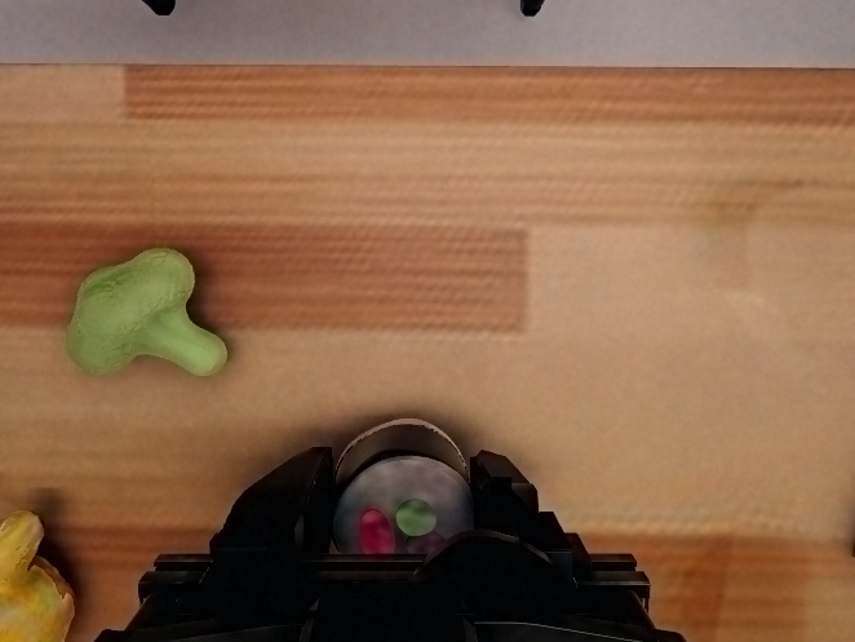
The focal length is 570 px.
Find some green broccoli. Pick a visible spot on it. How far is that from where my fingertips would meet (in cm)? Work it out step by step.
Where the fingertips would meet: pixel (401, 488), depth ≈ 15.9 cm
Green broccoli: pixel (141, 315), depth ≈ 14.4 cm
Forward = object depth − fingertip depth = 14.4 − 15.9 = -1.5 cm
Right of the fingertips ≈ -6.5 cm
Down from the fingertips ≈ -4.9 cm
Straight-line distance = √(forward² + right² + down²) = √((-1.5)² + (-6.5)² + (-4.9)²) = 8.3 cm
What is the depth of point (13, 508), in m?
0.174
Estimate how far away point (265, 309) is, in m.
0.169
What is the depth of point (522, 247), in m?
0.167
